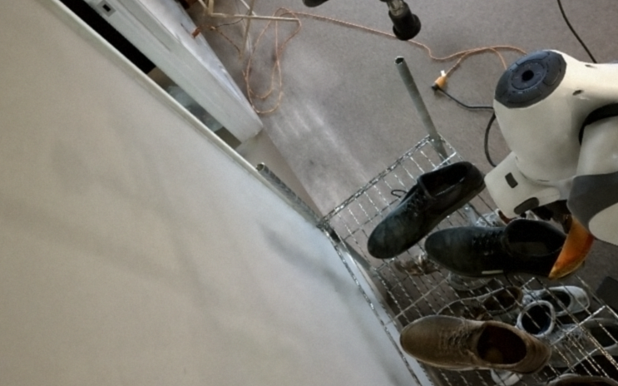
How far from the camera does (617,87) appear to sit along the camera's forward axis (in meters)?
0.412

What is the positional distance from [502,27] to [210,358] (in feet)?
6.497

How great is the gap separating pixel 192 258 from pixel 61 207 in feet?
0.632

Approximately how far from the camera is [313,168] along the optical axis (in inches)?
84.18

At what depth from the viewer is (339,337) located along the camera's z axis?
3.041ft

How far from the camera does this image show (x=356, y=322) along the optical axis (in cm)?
113.6

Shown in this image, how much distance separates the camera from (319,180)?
2088mm

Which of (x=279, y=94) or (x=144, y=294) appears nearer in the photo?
(x=144, y=294)

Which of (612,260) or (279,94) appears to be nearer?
(612,260)

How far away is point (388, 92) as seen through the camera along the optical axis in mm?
2126

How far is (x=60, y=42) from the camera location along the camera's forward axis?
2.462ft

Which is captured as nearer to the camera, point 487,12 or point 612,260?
point 612,260

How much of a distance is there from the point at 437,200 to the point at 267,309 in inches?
20.47

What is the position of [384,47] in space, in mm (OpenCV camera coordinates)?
(368, -701, 2263)

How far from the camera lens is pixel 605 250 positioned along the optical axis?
1.431 meters

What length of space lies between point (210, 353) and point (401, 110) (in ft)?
5.656

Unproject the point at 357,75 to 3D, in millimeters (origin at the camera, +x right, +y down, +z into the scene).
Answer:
(235, -567, 2267)
